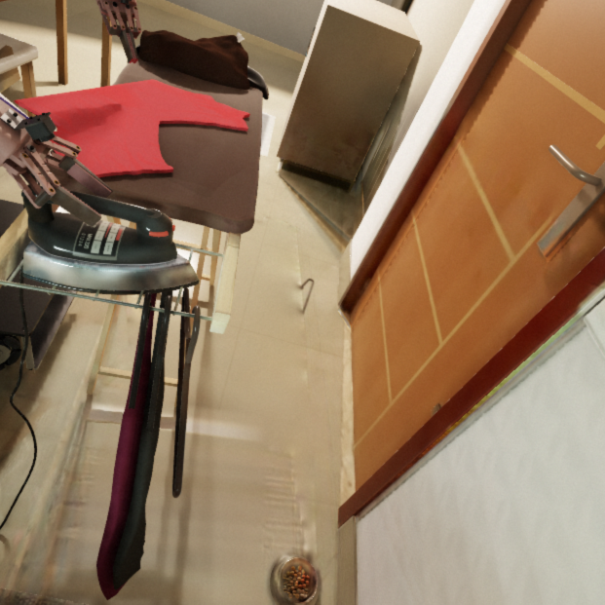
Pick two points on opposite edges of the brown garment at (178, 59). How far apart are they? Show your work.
True size ≈ 30.7 cm
Endpoints: (139, 58), (248, 61)
Size in the image = √((248 − 139)² + (61 − 58)²) = 109 px
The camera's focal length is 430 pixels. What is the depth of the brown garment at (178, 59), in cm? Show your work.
Depth = focal length × true size / size in the image = 430 × 30.7 / 109 = 121.1 cm
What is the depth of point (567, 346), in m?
0.691
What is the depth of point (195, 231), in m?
2.212
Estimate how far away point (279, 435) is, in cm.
153.4
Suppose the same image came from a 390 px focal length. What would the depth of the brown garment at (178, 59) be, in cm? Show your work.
Depth = focal length × true size / size in the image = 390 × 30.7 / 109 = 109.8 cm
